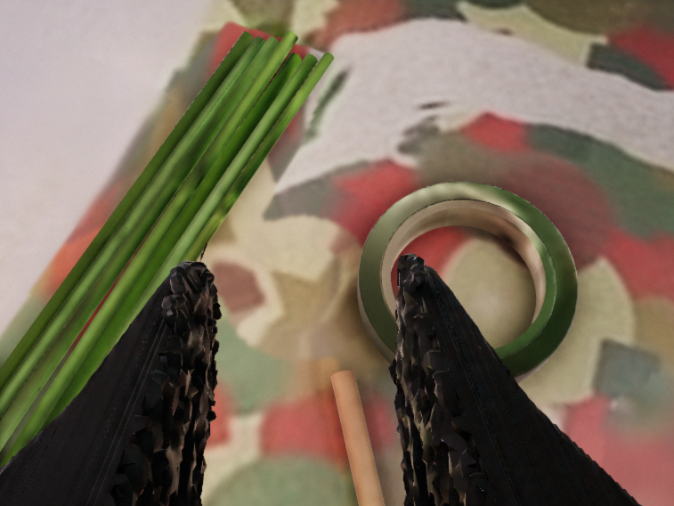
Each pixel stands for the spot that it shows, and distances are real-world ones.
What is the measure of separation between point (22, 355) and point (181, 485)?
0.512 feet

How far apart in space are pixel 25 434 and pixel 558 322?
15.2 cm

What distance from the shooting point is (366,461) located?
0.222 meters

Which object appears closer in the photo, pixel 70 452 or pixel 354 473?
pixel 70 452

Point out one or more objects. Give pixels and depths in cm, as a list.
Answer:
- green tape roll [380, 299]: 23.4 cm

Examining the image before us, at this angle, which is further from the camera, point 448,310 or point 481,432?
point 448,310

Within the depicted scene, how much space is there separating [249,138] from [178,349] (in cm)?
18.2

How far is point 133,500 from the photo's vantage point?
0.069 meters

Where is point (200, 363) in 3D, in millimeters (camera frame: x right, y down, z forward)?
(-18, 14, 106)

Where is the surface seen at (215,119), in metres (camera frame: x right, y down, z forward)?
(-0.040, -0.044, 0.266)

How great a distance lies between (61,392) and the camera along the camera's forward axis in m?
0.232

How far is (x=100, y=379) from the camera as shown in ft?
0.268

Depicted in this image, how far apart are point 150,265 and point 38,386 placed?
0.047 meters

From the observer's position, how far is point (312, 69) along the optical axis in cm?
27.6

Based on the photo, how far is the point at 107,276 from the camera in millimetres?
245

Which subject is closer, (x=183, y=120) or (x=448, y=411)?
(x=448, y=411)

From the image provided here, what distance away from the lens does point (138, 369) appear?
0.084 m

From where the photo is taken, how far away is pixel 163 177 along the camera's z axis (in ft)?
0.849
